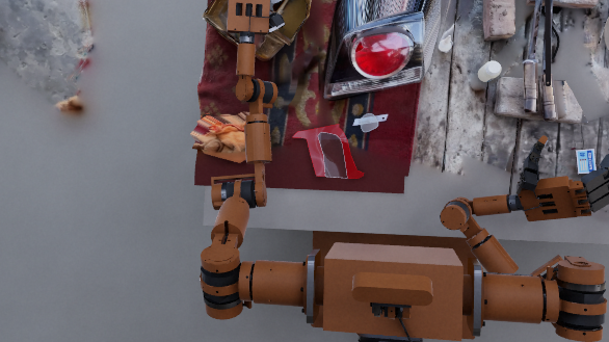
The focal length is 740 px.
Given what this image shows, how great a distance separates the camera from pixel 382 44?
2055 mm

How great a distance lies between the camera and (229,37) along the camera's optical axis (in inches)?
85.13

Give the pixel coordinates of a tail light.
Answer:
(397,40)

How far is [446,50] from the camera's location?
7.165 ft

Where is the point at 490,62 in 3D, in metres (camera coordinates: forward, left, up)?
(2.064, -0.502, 0.295)

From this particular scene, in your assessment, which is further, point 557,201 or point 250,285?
point 557,201

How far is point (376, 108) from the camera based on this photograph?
221.8 cm

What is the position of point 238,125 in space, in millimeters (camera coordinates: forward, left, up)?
(2204, 197, 136)

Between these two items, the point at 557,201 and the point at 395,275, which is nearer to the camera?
the point at 395,275

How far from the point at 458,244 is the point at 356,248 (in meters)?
0.961

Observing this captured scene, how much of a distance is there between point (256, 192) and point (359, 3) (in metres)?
0.616

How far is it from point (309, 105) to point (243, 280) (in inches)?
27.29

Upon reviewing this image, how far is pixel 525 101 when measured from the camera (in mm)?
2074

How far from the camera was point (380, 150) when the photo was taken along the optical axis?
2220mm

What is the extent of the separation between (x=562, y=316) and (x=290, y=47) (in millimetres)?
1070

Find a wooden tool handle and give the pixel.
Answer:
[549,114]

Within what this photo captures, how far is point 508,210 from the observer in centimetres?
201.8

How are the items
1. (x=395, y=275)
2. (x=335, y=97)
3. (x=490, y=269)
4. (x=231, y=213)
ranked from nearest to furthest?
1. (x=395, y=275)
2. (x=231, y=213)
3. (x=490, y=269)
4. (x=335, y=97)

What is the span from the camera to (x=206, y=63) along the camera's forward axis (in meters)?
2.276
